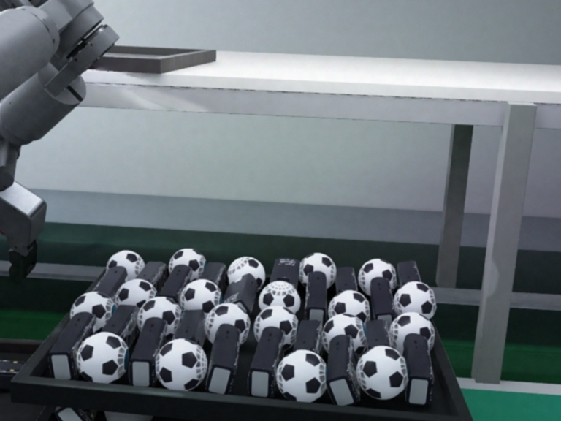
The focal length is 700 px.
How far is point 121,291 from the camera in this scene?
1.050 m

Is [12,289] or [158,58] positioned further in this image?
[12,289]

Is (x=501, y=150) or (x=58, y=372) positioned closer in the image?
(x=58, y=372)

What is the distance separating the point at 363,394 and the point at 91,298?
40.4cm

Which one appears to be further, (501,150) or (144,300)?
(501,150)

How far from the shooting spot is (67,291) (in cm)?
159.4

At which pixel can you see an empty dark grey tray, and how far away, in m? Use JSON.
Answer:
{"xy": [167, 58], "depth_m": 1.188}

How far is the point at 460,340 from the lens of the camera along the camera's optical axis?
1424 millimetres

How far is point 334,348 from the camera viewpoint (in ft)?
3.013

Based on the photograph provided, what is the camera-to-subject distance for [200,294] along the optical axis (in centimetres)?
105.5

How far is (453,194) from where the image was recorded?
1625 mm

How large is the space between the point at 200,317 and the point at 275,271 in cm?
22.1

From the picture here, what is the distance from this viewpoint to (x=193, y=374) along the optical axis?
2.811 ft

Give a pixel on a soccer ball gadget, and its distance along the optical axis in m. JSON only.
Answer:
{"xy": [318, 275], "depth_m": 1.139}

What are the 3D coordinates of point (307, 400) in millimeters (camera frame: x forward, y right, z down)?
(850, 33, 232)

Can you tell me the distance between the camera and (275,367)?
87.0 centimetres

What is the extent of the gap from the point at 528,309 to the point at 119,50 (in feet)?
3.582

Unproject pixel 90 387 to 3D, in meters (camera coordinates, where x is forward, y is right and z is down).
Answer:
(0.842, -0.229, 0.213)

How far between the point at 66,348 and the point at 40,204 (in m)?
0.403
